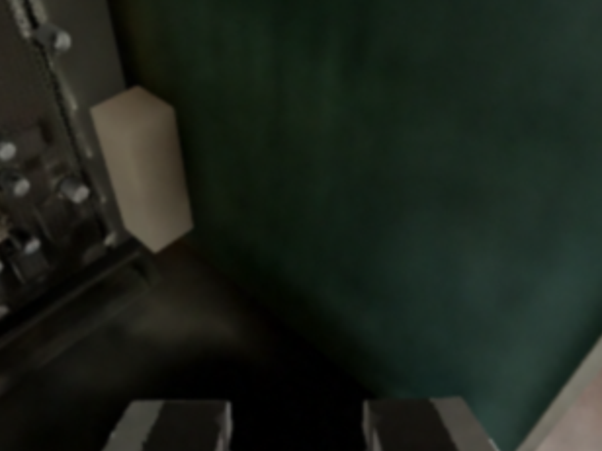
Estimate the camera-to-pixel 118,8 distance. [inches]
6.9 in

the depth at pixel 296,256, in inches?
7.1 in

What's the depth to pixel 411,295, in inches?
5.9 in

